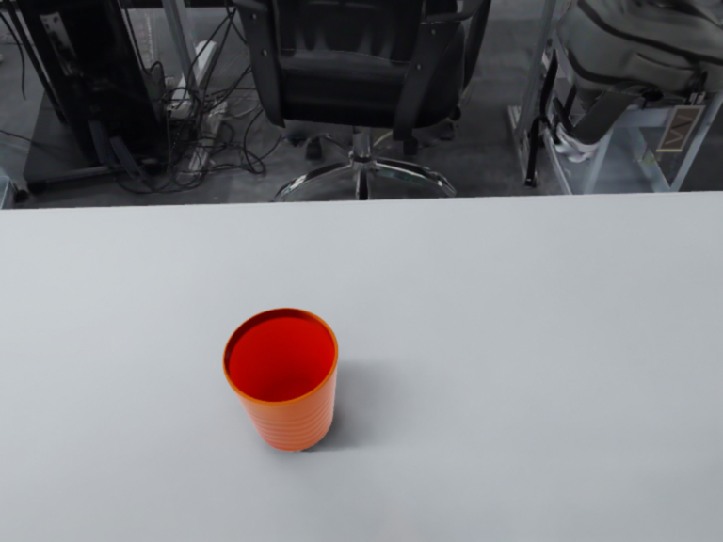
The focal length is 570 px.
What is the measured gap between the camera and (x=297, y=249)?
50.1cm

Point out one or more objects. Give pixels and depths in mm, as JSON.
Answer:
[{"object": "grey backpack", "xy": [625, 48], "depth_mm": 1101}, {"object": "computer", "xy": [112, 92], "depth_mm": 1500}, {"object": "orange cup", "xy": [285, 411], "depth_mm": 322}, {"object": "chair", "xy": [391, 54], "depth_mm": 1146}]

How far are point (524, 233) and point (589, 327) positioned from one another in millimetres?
109

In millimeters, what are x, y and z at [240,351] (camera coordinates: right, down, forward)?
(-76, 51, 356)

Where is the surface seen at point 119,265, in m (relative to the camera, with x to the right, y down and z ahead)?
(-0.210, -0.004, 0.492)

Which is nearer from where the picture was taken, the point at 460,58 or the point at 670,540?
the point at 670,540

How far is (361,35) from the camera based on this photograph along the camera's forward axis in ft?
3.701

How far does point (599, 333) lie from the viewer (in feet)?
1.431

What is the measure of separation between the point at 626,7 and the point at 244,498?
3.817ft

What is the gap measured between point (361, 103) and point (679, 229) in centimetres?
80.3

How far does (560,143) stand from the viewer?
165.9cm

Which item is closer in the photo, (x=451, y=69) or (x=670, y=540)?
(x=670, y=540)

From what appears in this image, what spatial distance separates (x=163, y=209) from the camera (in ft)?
1.771

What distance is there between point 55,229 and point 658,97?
1.123 meters

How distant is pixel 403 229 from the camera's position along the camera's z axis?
20.34 inches

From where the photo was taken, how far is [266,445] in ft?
1.246

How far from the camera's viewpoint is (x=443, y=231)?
51.3cm

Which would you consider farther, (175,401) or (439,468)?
(175,401)
